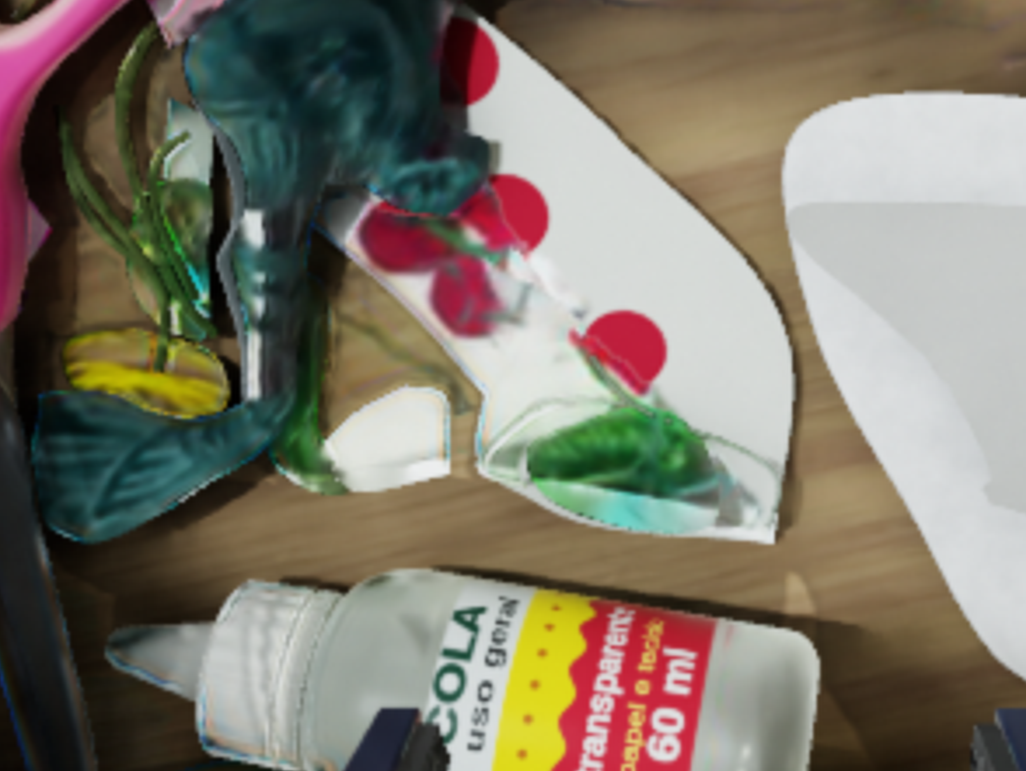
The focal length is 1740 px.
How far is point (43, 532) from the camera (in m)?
0.262
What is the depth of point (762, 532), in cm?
25.9
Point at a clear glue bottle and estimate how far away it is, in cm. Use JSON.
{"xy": [549, 748], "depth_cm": 23.3}
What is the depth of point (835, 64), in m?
0.239
